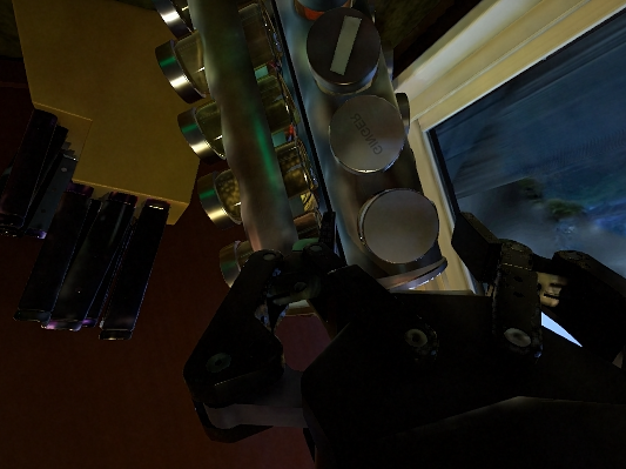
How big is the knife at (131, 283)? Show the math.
Real size ≈ 12.4 cm
Edges: (113, 339), (160, 199)
Size in the image = √((160 - 113)² + (339 - 199)²) = 148 px
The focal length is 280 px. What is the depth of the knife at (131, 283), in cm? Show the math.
Distance = focal length · real size / size in the image = 280 · 12.4 / 148 = 23.5 cm
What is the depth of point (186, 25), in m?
0.234
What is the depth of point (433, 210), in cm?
16.1
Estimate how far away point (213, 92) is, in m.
0.209
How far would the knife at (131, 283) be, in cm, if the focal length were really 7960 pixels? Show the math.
Distance = focal length · real size / size in the image = 7960 · 12.4 / 148 = 666.9 cm
